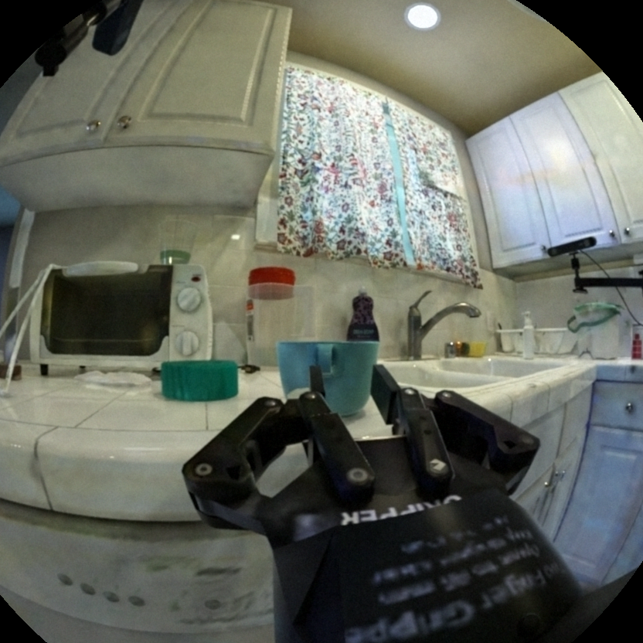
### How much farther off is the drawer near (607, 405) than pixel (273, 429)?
around 41.4 cm

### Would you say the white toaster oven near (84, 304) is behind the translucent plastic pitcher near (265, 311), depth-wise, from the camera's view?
no

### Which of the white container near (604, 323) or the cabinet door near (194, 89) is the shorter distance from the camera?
the cabinet door

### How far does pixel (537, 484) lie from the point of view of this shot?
around 37.4 cm

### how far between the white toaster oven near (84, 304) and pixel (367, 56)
around 162.7 cm

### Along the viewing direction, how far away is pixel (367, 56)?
around 95.9 cm

